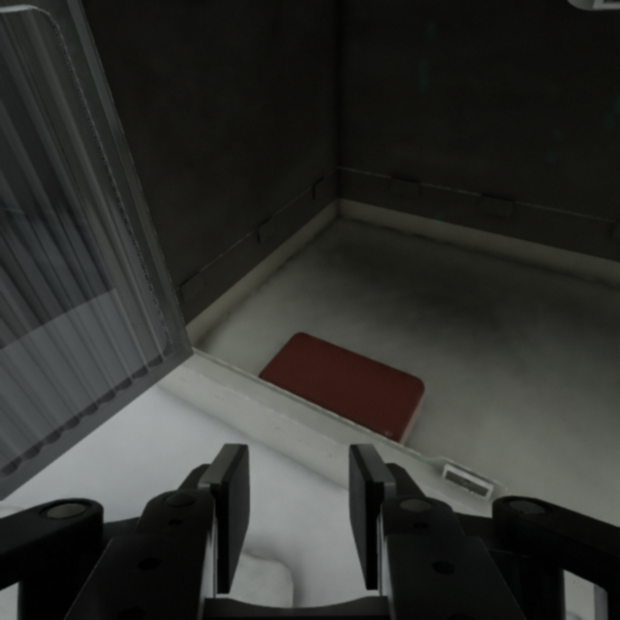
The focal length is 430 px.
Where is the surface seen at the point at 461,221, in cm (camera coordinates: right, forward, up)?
(15.1, 43.1, 8.8)

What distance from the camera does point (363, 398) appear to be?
0.262 meters

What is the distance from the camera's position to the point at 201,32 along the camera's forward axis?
0.861ft

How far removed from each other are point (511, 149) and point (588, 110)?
0.059 metres

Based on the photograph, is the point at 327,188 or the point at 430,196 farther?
the point at 327,188

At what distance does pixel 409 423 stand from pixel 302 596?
107 millimetres

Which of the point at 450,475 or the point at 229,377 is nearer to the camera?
the point at 450,475

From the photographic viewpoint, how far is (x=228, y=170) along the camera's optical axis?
1.057ft

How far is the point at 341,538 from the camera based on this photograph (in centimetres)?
24.3

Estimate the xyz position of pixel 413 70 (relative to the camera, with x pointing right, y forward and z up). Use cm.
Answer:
(8.9, 37.5, 20.8)

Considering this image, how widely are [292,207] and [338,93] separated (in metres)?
0.121

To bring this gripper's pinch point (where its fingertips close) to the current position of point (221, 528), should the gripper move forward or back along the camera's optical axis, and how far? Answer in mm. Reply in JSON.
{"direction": "back", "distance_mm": 36}

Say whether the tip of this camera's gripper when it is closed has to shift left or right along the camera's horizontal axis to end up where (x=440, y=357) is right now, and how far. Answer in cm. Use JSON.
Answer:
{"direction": "right", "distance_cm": 10.3}

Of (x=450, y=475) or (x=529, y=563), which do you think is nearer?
(x=529, y=563)

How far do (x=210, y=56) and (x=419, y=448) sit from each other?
0.926 ft

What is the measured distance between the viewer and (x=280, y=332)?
361 millimetres

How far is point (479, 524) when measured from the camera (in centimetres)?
7.7

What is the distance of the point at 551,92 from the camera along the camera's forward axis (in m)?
0.332

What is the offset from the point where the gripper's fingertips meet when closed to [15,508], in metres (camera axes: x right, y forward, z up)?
(-0.143, 0.091, -0.051)

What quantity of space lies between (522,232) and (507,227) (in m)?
0.015

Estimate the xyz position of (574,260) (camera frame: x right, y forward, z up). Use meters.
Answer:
(0.242, 0.396, 0.046)

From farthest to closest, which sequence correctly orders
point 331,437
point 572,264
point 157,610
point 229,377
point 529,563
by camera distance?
1. point 572,264
2. point 229,377
3. point 331,437
4. point 529,563
5. point 157,610

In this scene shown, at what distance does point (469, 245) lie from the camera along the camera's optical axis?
0.442 metres

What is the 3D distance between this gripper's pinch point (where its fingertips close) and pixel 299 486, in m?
0.157

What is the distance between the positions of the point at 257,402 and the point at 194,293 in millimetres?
113

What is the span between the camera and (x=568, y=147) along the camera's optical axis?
348 millimetres

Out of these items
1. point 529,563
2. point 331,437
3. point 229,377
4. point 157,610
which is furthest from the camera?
point 229,377
